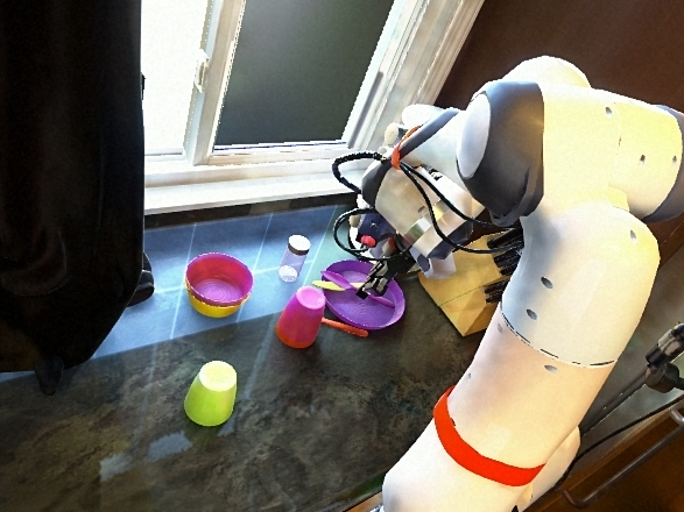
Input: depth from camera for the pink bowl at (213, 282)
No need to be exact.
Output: roughly 43 inches
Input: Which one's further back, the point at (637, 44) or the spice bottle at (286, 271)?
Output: the spice bottle at (286, 271)
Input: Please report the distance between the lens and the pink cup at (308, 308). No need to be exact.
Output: roughly 40 inches
